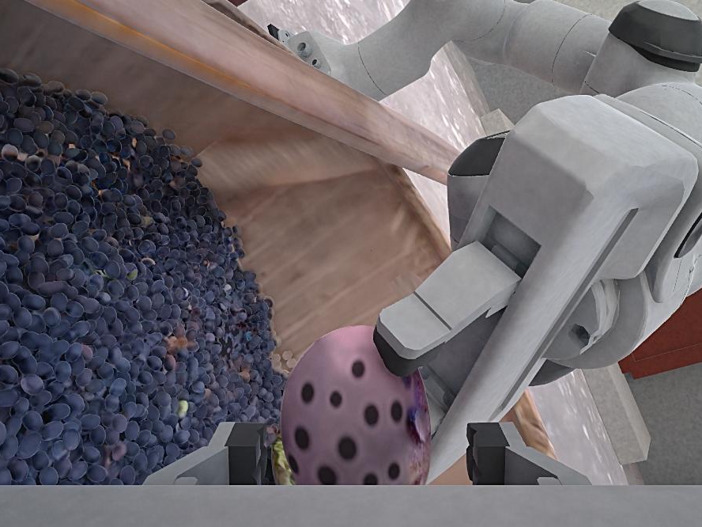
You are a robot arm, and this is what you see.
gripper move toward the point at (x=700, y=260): 7 in right, 2 in up, 4 in forward
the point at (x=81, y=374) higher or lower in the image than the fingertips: higher
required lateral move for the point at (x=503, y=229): right
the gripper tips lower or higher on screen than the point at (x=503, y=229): lower
